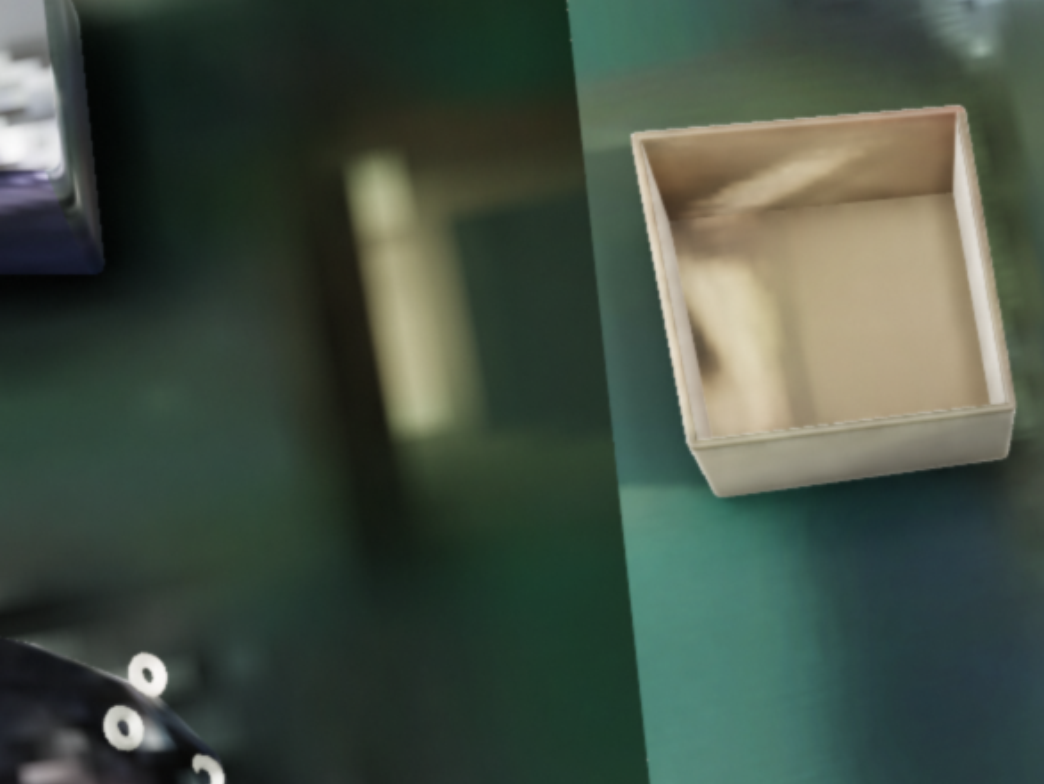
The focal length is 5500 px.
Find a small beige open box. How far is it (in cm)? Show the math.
Location: (875, 291)
Edge pixels: (798, 119), (858, 479)
Size in pixels = sqrt((858 - 798)^2 + (479 - 119)^2) = 365 px
Actual size ≈ 13.3 cm
Distance from the camera = focal length * actual size / size in pixels = 5500 * 13.3 / 365 = 200.4 cm
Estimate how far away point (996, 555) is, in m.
1.998
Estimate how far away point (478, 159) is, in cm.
207.2
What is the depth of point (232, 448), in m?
2.029
